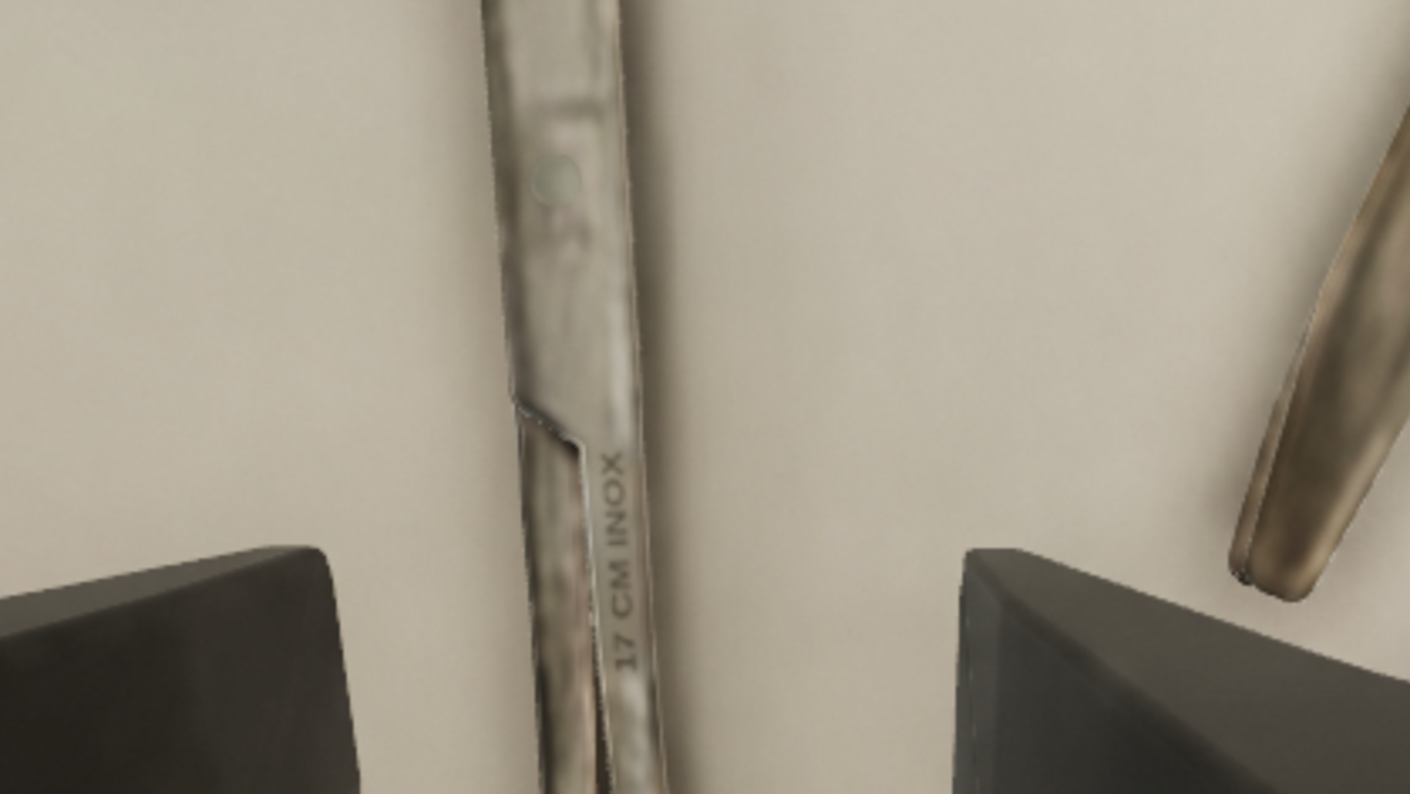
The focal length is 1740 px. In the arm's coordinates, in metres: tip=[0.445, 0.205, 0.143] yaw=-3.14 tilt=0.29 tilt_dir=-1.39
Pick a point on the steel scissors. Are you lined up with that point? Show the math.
Steel scissors: at (573, 109)
Going straight down, the gripper lands at: (787, 455)
Offset right in the picture ≈ -0.018 m
Offset up in the picture ≈ 0.030 m
Picture right, in the arm's axes = (cos(yaw), sin(yaw)) = (cos(-3.14), sin(-3.14)) = (-1.000, -0.002)
Picture up, in the arm's axes = (-sin(yaw), cos(yaw)) = (0.002, -1.000)
Move = offset right · picture right + offset up · picture up = -0.018 · (-1.000, -0.002) + 0.030 · (0.002, -1.000) = (0.018, -0.030) m
Target = tip + move = (0.445, 0.205) + (0.018, -0.030) = (0.463, 0.175) m
Length of the move = √(0.018² + (-0.030)²) = 0.035 m
Lined up (within 0.02 m)? 0.035 ≥ 0.02, so no
